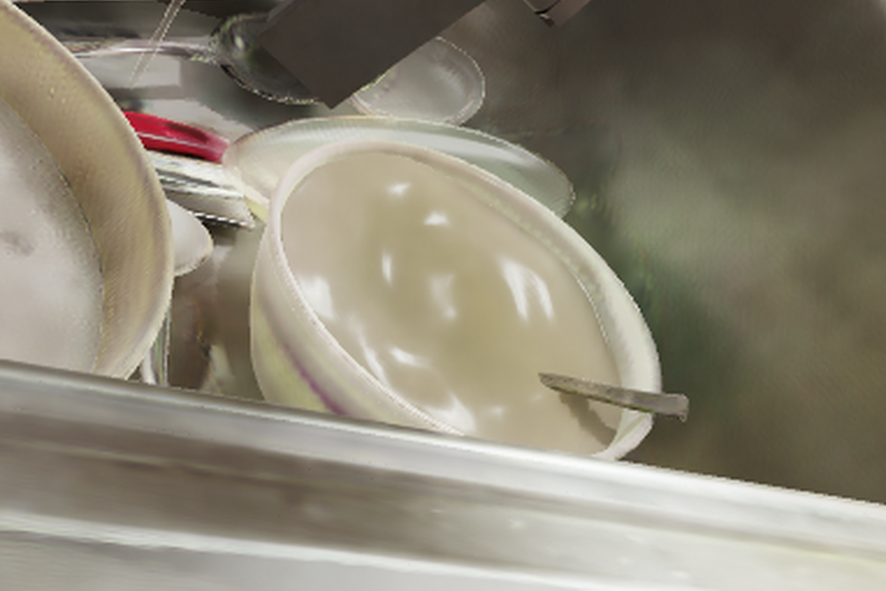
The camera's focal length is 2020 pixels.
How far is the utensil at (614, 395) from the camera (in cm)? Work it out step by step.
Actual span ≈ 3.9 cm
Edge pixels: (542, 383), (688, 409)
Span in pixels = sqrt((688 - 542)^2 + (409 - 383)^2) = 148 px
Distance = focal length * actual span / span in pixels = 2020 * 3.9 / 148 = 53.2 cm
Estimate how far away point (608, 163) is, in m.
0.644
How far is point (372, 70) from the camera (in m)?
0.425
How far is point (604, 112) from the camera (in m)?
0.653
